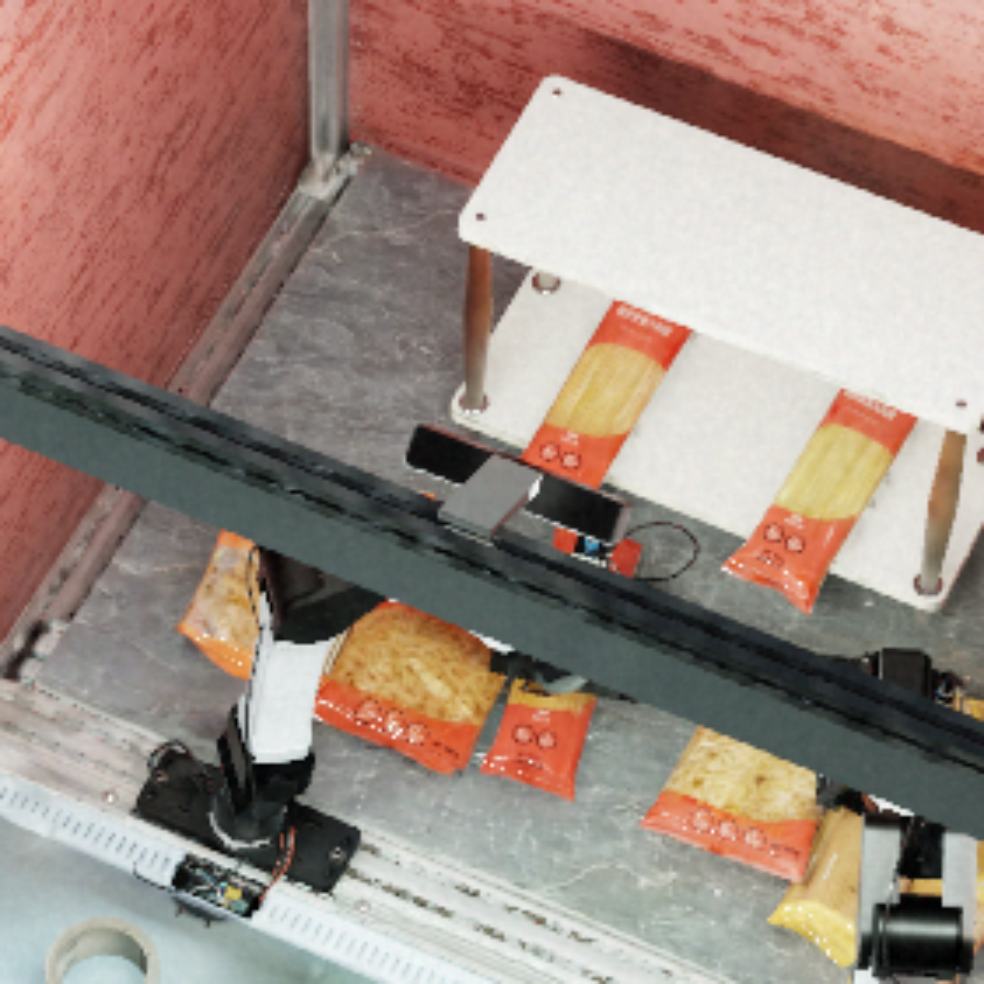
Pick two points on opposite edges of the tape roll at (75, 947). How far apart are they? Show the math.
True size ≈ 9.7 cm
Opposite edges: (45, 952), (156, 952)
Size in pixels = 156 − 45 = 111 px
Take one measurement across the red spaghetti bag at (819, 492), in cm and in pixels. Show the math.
True size ≈ 7.7 cm
Opposite edges: (788, 474), (860, 515)
Size in pixels = √((860 − 788)² + (515 − 474)²) = 83 px
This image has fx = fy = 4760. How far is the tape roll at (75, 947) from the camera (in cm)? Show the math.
Depth = focal length × true size / size in pixels = 4760 × 9.7 / 111 = 416.0 cm
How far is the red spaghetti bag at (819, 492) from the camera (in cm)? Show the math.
Depth = focal length × true size / size in pixels = 4760 × 7.7 / 83 = 441.6 cm
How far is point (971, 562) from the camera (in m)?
4.453
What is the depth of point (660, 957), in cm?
420.9
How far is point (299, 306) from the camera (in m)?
4.637
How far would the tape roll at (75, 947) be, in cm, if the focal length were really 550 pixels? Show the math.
Depth = focal length × true size / size in pixels = 550 × 9.7 / 111 = 48.1 cm
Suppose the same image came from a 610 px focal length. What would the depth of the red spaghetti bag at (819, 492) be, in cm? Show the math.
Depth = focal length × true size / size in pixels = 610 × 7.7 / 83 = 56.6 cm
